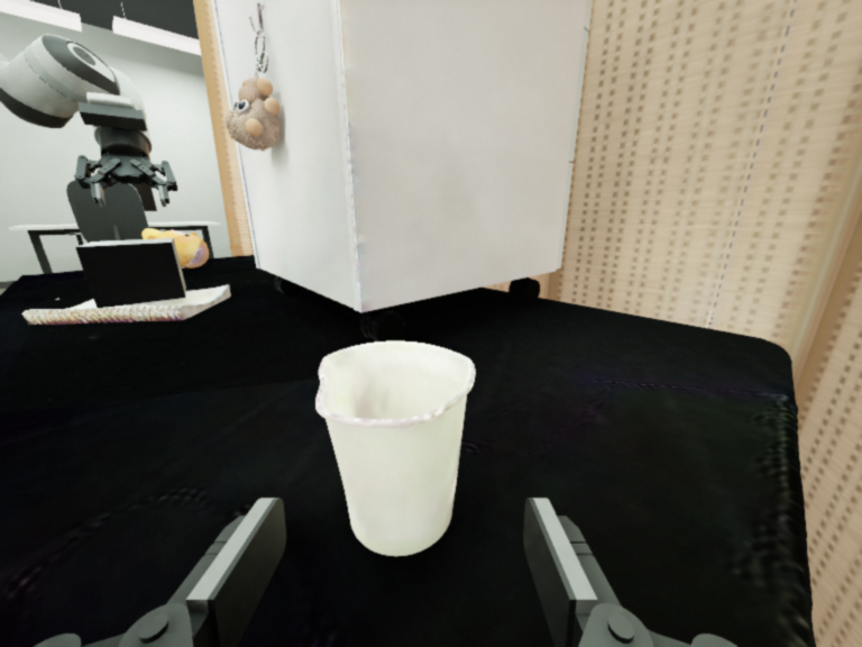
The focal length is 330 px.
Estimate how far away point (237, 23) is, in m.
0.437
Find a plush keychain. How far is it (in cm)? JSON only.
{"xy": [248, 115], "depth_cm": 37.1}
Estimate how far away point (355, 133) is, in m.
0.290
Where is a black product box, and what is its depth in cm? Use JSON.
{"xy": [134, 282], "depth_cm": 49.7}
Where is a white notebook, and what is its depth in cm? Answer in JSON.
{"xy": [184, 311], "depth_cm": 49.1}
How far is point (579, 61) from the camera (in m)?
0.472
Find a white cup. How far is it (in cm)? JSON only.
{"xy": [374, 420], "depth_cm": 11.4}
